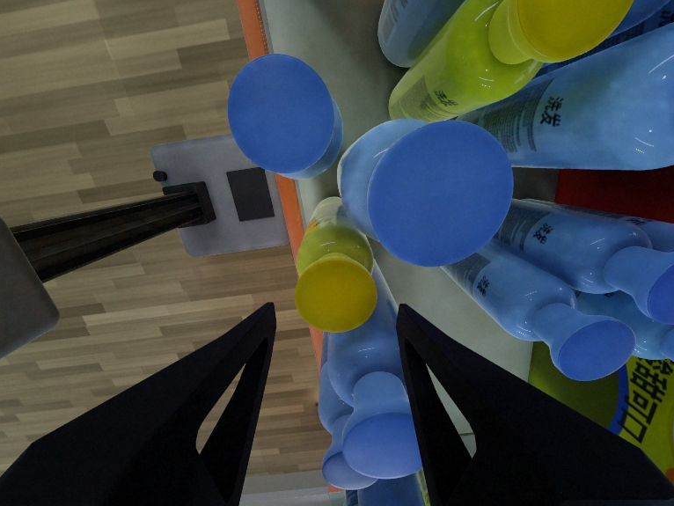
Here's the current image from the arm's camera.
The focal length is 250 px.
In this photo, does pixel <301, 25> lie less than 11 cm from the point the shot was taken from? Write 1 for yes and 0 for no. 0
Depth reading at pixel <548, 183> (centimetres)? 28.9 cm from the camera.
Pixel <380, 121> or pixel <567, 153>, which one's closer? The closer one is pixel <567, 153>.
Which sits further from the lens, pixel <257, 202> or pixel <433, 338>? Pixel <257, 202> sits farther back.
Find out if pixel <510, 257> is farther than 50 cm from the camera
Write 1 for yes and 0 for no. 0
